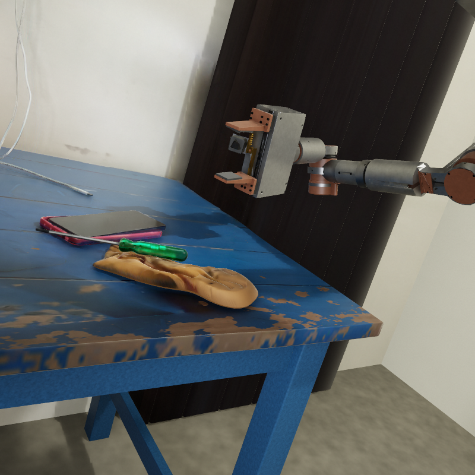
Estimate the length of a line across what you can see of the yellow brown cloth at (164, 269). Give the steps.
Real span ≈ 20.2 cm
Endpoints: (105, 252), (256, 296)
Apparent span = √((256 − 105)² + (296 − 252)²) = 157 px
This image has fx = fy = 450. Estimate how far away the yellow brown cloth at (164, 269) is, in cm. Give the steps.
Depth = focal length × real span / apparent span = 450 × 20.2 / 157 = 57.9 cm
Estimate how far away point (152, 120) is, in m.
1.165
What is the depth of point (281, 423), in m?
0.706
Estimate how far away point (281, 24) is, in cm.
116.0
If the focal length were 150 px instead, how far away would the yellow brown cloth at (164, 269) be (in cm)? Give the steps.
Depth = focal length × real span / apparent span = 150 × 20.2 / 157 = 19.3 cm
